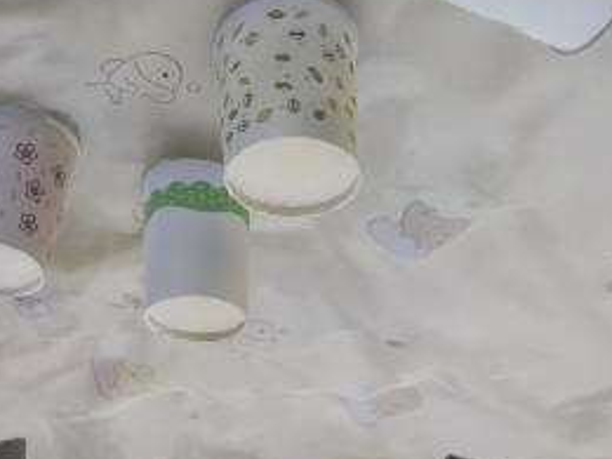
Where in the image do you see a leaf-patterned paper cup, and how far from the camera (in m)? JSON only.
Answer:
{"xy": [295, 170], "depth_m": 0.346}

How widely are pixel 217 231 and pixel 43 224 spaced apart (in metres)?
0.083

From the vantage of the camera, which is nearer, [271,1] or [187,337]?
[271,1]

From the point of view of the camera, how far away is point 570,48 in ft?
0.976

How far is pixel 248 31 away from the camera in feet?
1.143

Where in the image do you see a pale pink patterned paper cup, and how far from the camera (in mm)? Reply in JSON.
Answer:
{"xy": [5, 196], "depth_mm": 384}

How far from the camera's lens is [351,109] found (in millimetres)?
343

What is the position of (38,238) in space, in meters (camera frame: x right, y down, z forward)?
(-0.122, 0.004, 0.390)

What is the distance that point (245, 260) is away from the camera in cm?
43.3

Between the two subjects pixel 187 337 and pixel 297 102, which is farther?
pixel 187 337

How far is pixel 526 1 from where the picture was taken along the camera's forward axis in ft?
0.917

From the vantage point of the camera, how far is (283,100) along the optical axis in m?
0.327

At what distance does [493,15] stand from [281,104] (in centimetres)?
8.1

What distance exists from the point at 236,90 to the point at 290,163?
0.035 meters

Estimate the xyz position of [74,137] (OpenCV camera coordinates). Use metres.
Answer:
(-0.115, -0.046, 0.423)

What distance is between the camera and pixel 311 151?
33.6 cm

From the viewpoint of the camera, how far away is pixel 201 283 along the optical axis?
0.405 meters

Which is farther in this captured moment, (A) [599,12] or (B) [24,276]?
(B) [24,276]

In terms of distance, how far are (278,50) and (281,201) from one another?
0.063m
